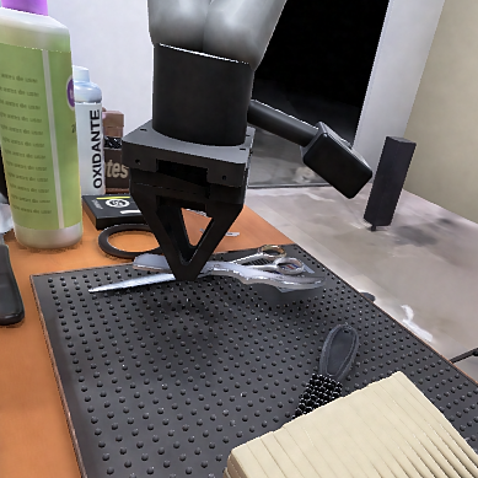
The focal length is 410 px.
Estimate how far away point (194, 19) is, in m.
0.209
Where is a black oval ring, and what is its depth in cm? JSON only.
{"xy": [114, 251], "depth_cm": 36.0}
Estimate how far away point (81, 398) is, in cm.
22.3
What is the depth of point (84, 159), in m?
0.427
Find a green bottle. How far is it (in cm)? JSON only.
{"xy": [47, 170], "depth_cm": 31.8}
